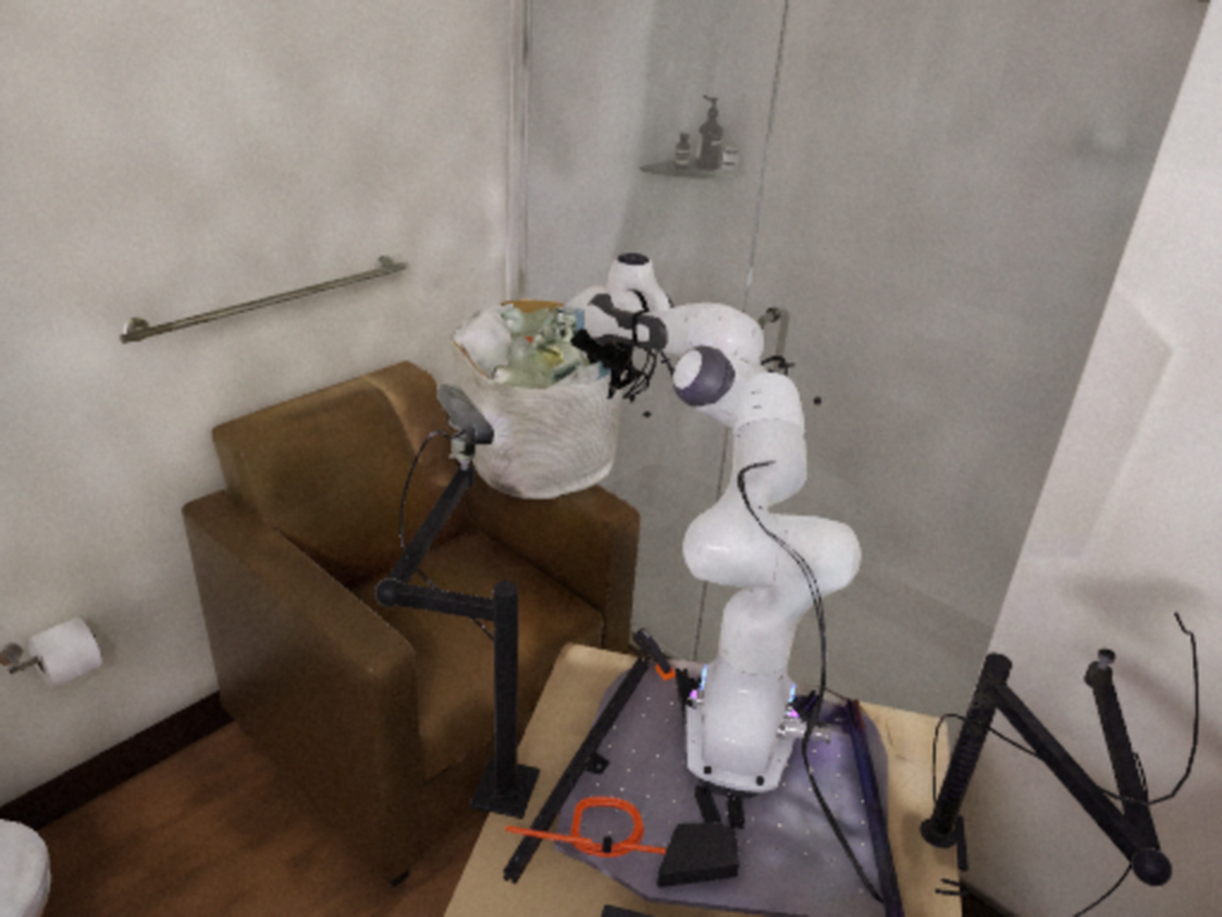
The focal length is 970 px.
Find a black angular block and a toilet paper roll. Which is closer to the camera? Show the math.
Black angular block: pixel (700, 863), depth: about 134.6 cm
Toilet paper roll: pixel (65, 657), depth: about 200.6 cm
Compare the depths: 134.6 < 200.6
Closer: black angular block
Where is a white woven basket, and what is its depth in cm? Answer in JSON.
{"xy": [531, 445], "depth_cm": 217.4}
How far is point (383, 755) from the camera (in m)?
1.903
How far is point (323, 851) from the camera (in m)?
2.255
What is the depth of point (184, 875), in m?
2.180
